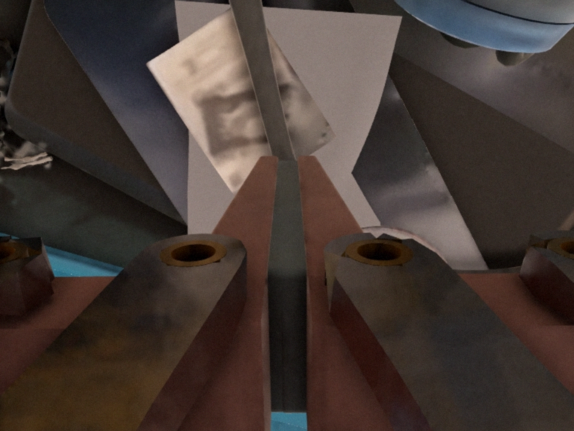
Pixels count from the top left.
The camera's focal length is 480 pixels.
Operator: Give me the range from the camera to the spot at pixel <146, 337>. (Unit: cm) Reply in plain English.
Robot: It's roughly 3.0 centimeters from the lens.
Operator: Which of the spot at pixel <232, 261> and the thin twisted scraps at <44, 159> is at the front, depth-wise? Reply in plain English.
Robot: The nearer one is the spot at pixel <232, 261>.
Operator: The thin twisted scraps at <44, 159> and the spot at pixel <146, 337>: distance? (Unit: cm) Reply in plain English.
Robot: 14.0 centimeters or so.
